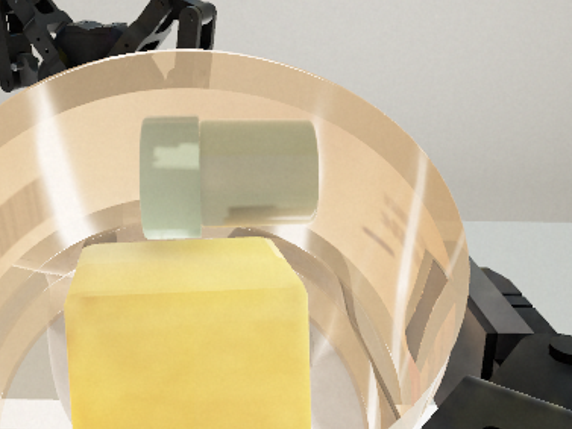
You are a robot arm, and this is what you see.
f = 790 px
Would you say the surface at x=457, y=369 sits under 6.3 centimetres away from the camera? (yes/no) no
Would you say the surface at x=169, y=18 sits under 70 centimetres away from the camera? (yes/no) yes
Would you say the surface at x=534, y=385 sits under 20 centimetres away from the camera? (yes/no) yes
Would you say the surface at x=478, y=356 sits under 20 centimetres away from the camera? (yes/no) yes
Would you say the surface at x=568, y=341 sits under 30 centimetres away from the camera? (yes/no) yes
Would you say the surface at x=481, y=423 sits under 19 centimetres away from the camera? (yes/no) yes
